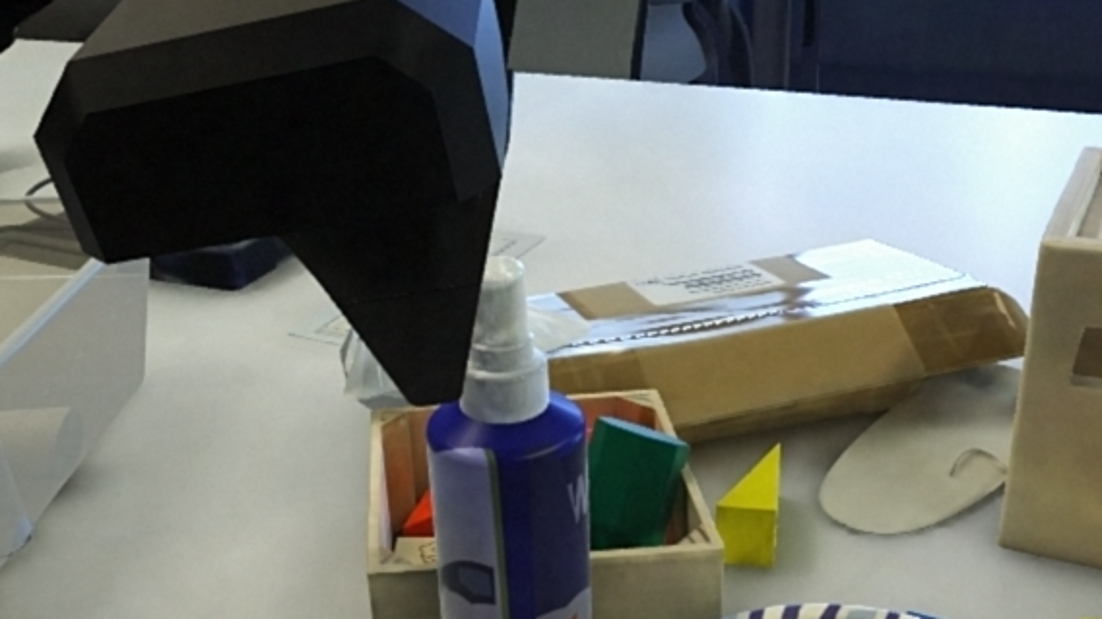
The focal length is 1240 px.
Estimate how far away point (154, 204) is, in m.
0.167
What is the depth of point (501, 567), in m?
0.394
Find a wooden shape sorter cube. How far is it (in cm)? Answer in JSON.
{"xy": [1077, 400], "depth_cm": 49.8}
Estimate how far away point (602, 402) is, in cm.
56.9
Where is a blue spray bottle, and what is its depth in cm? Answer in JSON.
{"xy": [493, 548], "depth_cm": 39.1}
